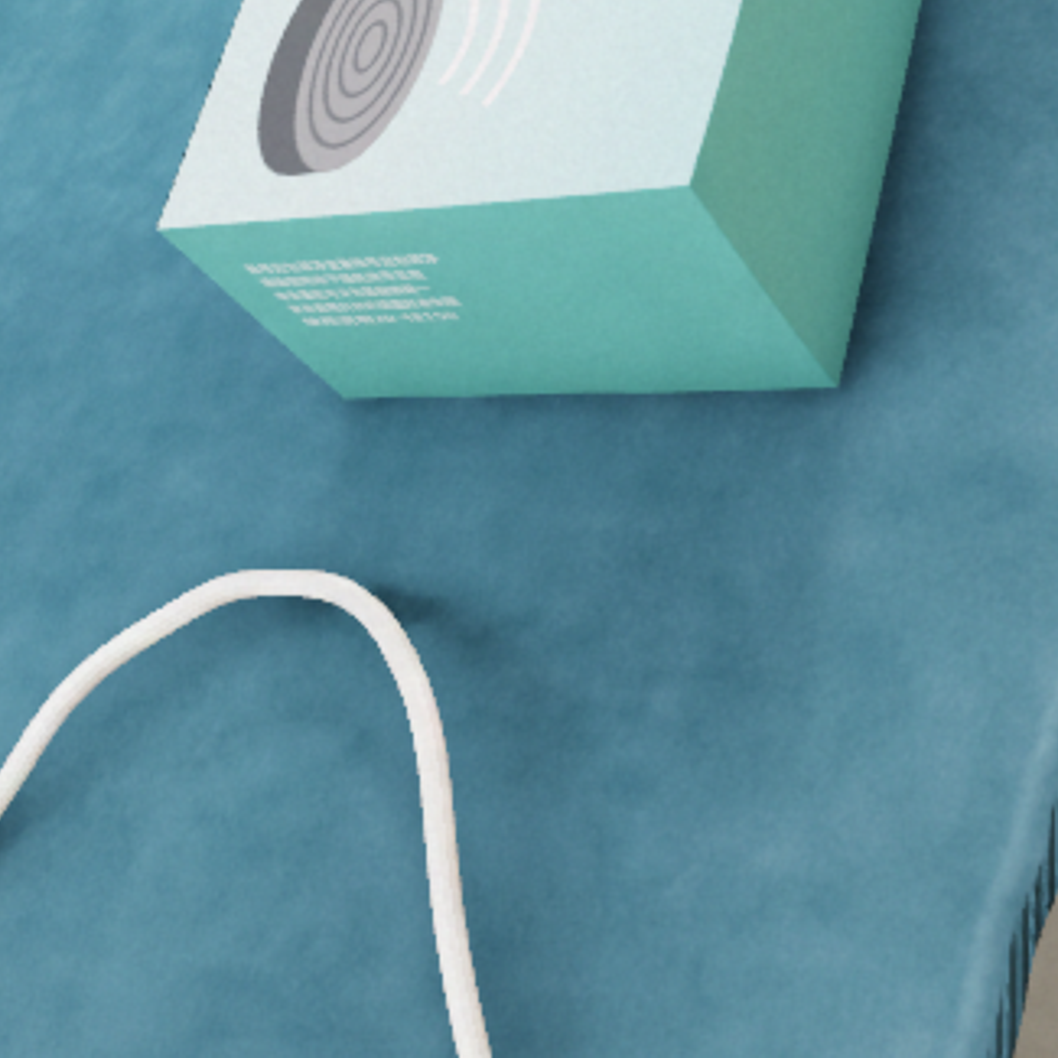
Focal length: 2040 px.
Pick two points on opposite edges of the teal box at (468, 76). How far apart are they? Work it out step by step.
Actual span ≈ 18.9 cm
Edge pixels: (214, 76), (904, 76)
Span in pixels = 904 − 214 = 690 px
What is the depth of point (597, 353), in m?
0.547
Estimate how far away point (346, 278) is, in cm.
54.4
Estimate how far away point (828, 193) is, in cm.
52.6
